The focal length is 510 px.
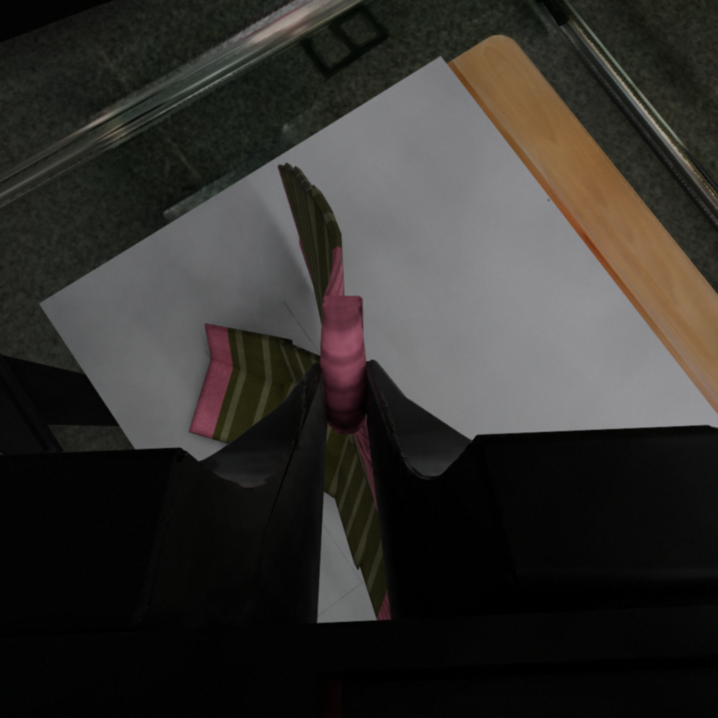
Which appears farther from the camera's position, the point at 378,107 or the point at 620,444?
the point at 378,107

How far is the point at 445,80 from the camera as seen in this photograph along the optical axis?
56.6cm

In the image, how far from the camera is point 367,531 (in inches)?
14.96

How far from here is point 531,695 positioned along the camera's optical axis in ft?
0.090

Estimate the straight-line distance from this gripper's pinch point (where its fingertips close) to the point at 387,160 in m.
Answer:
0.458

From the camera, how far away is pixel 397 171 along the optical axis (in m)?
0.548

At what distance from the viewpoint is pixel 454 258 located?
1.763 ft

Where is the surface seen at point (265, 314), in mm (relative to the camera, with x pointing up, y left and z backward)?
(45, 94, -519)

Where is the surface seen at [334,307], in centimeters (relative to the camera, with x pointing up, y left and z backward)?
(1.4, 0.7, -14.2)

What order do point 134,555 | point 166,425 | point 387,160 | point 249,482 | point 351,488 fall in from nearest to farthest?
point 134,555
point 249,482
point 351,488
point 166,425
point 387,160

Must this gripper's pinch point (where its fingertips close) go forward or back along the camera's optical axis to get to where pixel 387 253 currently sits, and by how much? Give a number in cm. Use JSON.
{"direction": "forward", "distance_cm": 39.0}

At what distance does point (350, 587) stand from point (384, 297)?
284 mm

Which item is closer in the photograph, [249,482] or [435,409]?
[249,482]

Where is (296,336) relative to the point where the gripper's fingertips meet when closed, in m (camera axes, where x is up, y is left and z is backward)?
(0.022, 0.059, -0.373)

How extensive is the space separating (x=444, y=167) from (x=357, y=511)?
369 millimetres

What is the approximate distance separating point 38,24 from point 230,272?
0.980 m

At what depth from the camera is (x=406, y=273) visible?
1.746 ft

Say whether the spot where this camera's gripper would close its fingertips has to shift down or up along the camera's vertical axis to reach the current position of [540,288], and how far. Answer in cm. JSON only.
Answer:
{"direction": "up", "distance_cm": 7.3}

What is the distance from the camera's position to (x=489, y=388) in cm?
51.9

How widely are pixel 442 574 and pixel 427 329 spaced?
482mm

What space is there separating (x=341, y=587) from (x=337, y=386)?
405 mm

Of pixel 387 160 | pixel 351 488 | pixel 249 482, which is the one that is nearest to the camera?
pixel 249 482

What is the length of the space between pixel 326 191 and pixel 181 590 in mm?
542

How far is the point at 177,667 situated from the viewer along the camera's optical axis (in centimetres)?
2.7

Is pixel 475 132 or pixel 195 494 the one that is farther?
pixel 475 132

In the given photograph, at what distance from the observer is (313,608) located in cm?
11.2

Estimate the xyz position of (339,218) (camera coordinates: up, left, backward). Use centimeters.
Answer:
(14.7, 2.1, -53.7)
